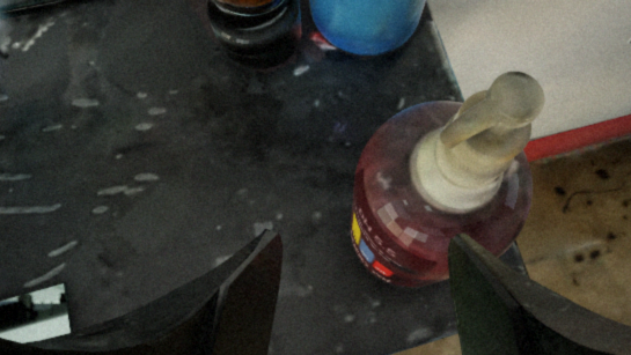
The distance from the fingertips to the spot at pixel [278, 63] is 29.7 cm.
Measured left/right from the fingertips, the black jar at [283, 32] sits 6.8 cm to the left.
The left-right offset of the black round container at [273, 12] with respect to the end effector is 7.5 cm to the left.
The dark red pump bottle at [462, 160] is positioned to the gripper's right.
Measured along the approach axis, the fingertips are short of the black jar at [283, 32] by 25.4 cm.
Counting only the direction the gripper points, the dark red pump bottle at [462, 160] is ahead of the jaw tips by 3.9 cm.
